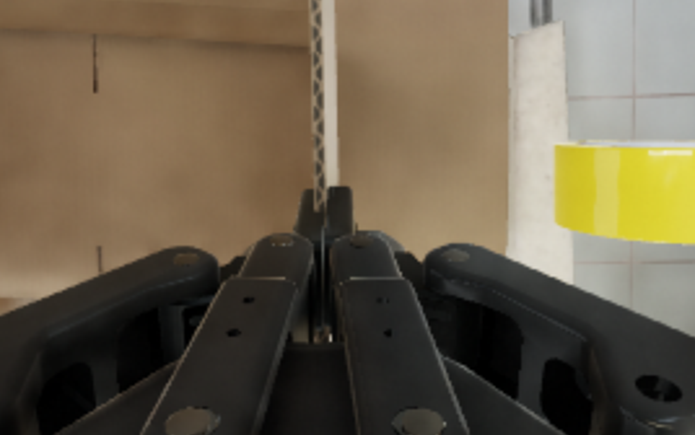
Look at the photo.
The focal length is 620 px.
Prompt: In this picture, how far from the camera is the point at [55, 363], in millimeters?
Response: approx. 100 millimeters

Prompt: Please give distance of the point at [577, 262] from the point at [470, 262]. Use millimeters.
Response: approx. 1192 millimeters

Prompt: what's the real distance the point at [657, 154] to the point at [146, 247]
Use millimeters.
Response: approx. 394 millimeters

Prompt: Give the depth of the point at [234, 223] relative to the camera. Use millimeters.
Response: approx. 516 millimeters

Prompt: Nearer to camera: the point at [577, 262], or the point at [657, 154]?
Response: the point at [657, 154]

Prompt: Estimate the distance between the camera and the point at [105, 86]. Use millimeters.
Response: approx. 499 millimeters

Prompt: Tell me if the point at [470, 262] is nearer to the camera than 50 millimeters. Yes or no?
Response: no

